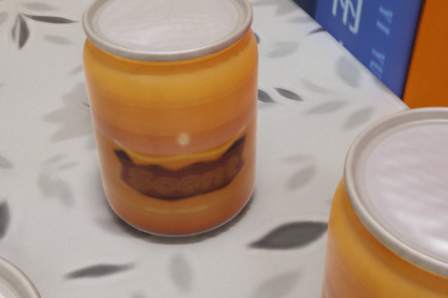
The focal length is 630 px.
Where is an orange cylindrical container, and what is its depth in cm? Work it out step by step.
Position in the image: (152, 149)
Endpoints: (89, 106), (257, 106)
Span in pixels = 257 - 89 = 168 px
Real span ≈ 6.2 cm
Distance = focal length * real span / span in pixels = 630 * 6.2 / 168 = 23.2 cm
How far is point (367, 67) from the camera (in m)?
0.367
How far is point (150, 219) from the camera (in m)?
0.245
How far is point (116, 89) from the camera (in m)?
0.213
